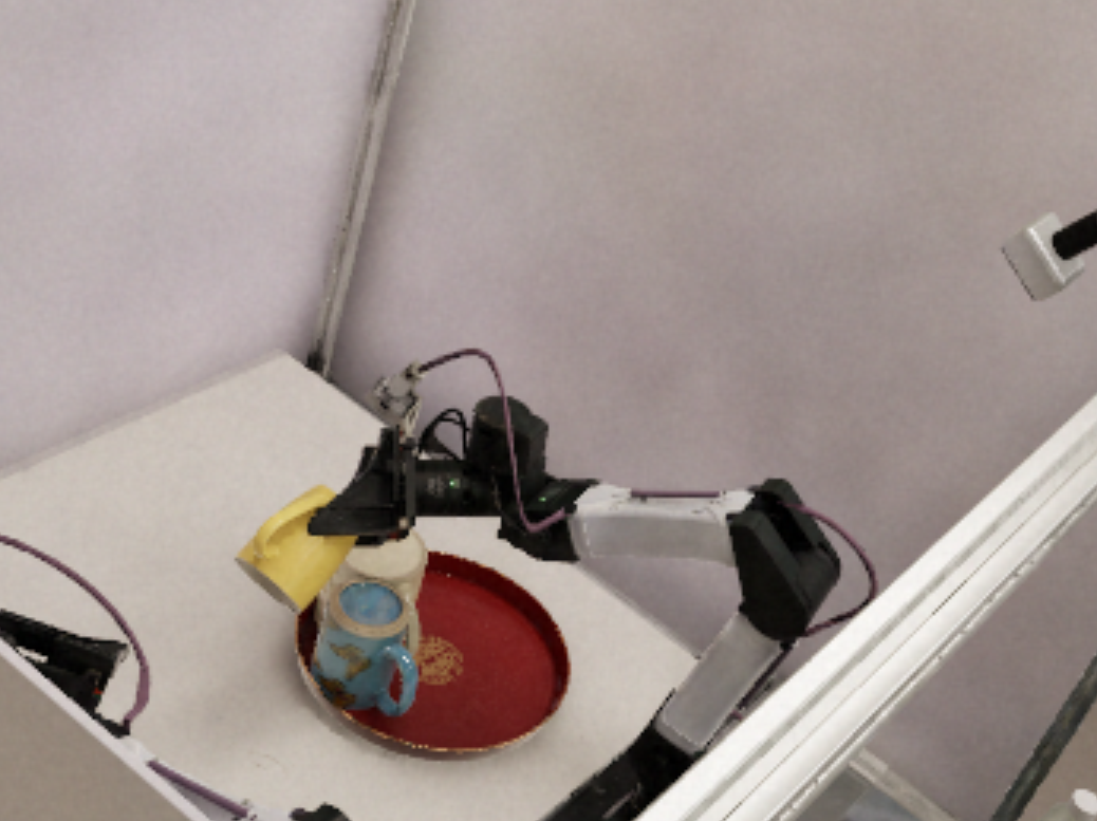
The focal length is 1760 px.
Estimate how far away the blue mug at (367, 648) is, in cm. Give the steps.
True span ≈ 13.7 cm
Edge pixels: (358, 709), (378, 580)
Span in pixels = √((378 - 358)² + (709 - 580)²) = 131 px
Depth = focal length × true span / span in pixels = 1760 × 13.7 / 131 = 184.1 cm
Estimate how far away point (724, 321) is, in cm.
195.4
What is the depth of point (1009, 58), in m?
1.652
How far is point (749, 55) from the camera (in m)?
1.805
